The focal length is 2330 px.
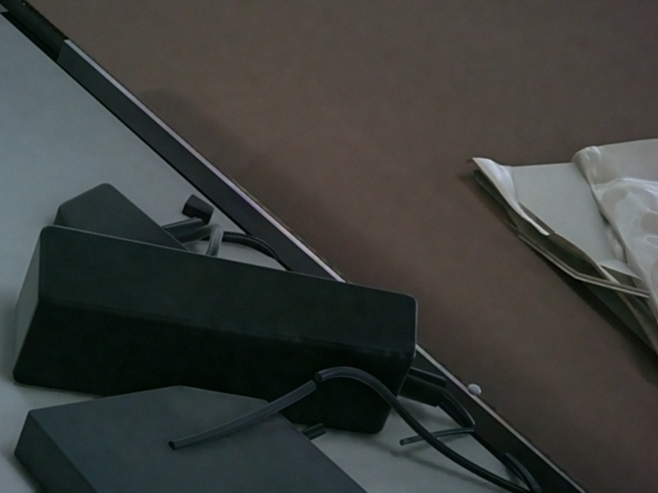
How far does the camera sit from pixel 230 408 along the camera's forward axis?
115.8 cm

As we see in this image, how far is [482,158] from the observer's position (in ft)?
4.84

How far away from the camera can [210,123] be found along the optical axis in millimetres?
1430

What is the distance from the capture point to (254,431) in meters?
1.15

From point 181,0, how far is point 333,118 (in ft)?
0.48

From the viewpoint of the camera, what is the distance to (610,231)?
145.2cm

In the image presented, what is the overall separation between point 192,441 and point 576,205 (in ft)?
1.44

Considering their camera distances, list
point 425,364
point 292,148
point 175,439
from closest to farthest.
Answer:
point 175,439
point 425,364
point 292,148

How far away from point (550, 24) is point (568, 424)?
52.6 centimetres

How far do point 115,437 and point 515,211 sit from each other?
420 millimetres

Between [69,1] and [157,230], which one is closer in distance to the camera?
[157,230]

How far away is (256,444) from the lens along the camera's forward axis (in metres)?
1.14

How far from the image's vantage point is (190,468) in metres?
1.11

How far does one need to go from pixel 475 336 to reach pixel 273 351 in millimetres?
183

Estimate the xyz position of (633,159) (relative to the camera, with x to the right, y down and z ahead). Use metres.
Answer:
(0.202, -0.057, 1.545)

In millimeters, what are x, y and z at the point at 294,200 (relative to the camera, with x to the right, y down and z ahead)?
(-21, -27, 1386)

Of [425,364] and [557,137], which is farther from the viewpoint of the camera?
[557,137]

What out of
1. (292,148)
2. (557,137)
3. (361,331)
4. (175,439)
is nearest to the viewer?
(175,439)

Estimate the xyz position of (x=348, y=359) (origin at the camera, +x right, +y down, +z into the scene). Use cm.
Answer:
(1.0, 5.8, 119.5)

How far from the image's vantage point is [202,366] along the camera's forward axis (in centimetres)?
117.8

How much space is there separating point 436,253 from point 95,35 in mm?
267

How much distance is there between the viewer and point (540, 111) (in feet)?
5.27

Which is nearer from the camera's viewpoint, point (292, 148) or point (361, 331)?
point (361, 331)
